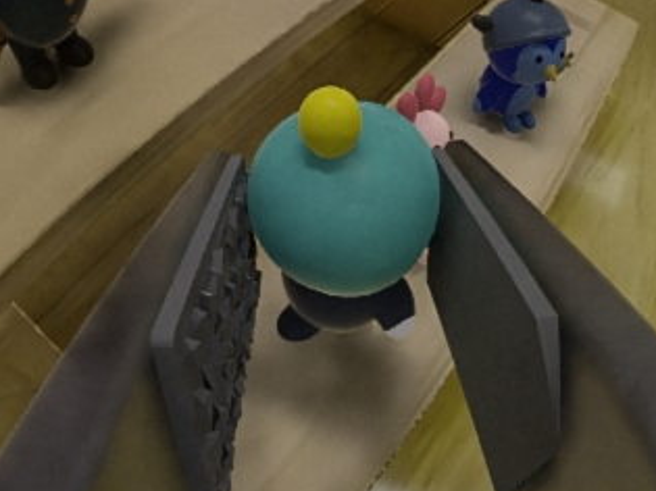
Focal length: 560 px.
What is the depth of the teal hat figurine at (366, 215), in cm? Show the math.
Physical size ≈ 2.6 cm
Edge pixels: (250, 215), (437, 215)
Size in the image = 437 - 250 = 187 px
Distance = focal length × physical size / size in the image = 560 × 2.6 / 187 = 7.8 cm
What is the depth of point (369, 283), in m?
0.078
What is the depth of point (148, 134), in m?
0.099
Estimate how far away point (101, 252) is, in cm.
20.4
